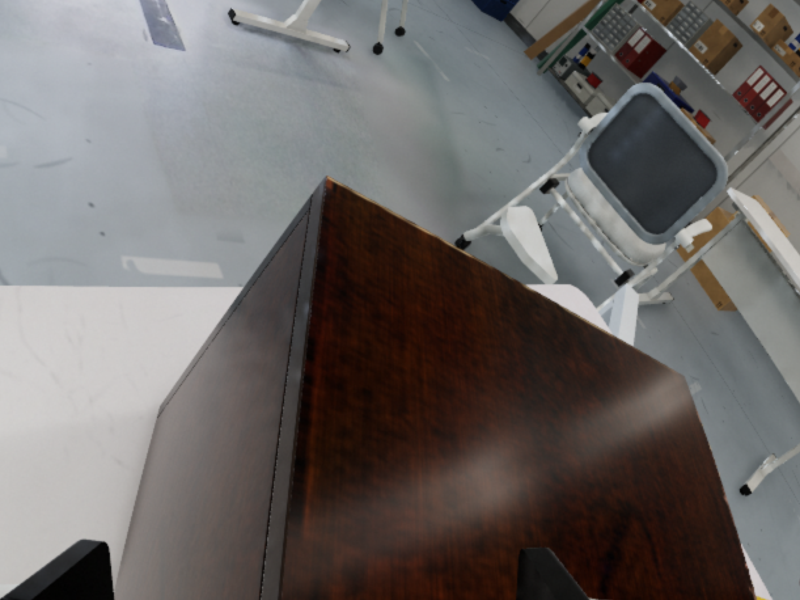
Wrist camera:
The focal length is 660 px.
Is the surface at (472, 265) located on the left relative to the gripper in this image? no
how far is the surface at (77, 498) away from the gripper tips
Use cm. Round it. 25 cm
The surface at (472, 265): how far in front of the fingers, along the direction the hand points? Use cm. Round it. 16 cm
Report the surface at (472, 265)'s offset above or below the gripper's aim line in the end effector's frame. Use cm. Round it. up 8 cm
